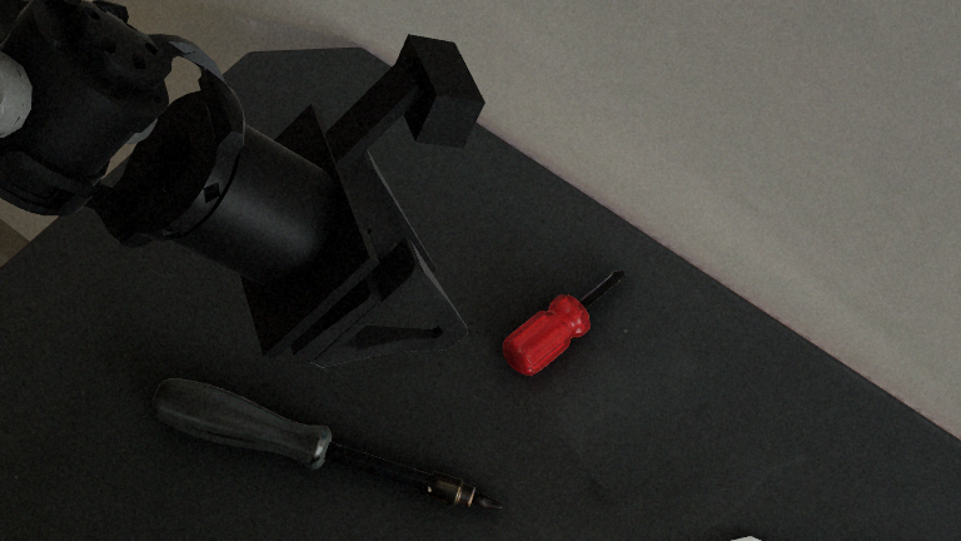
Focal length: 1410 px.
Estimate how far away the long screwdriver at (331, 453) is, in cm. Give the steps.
Actual span ≈ 16.7 cm
Opposite edges: (154, 394), (471, 500)
Span in pixels = sqrt((471 - 154)^2 + (500 - 394)^2) = 334 px
Depth = focal length * actual span / span in pixels = 1410 * 16.7 / 334 = 70.5 cm
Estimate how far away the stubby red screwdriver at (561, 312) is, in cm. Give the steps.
Actual span ≈ 2.4 cm
Opposite edges: (552, 300), (580, 335)
Span in pixels = sqrt((580 - 552)^2 + (335 - 300)^2) = 45 px
Depth = focal length * actual span / span in pixels = 1410 * 2.4 / 45 = 75.2 cm
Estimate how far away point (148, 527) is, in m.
0.693
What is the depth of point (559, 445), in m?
0.732
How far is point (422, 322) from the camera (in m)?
0.764
